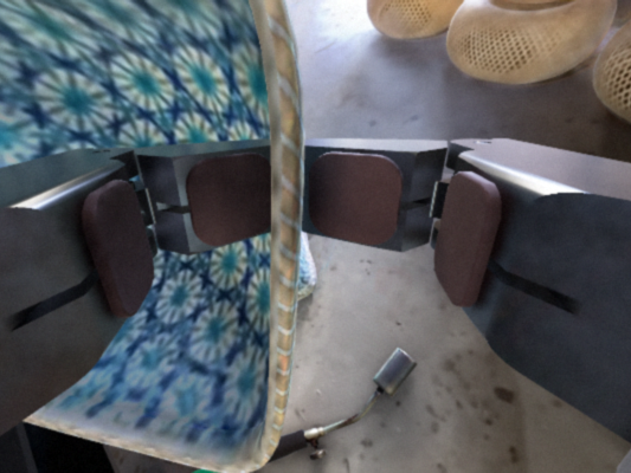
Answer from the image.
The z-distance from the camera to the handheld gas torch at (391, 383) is 489 mm.
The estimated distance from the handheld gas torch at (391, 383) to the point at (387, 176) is 484 mm.
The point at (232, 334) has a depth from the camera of 196 mm.
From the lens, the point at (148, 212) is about 93 mm away.
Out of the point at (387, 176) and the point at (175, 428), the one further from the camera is the point at (175, 428).
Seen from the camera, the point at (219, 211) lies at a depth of 95 mm.
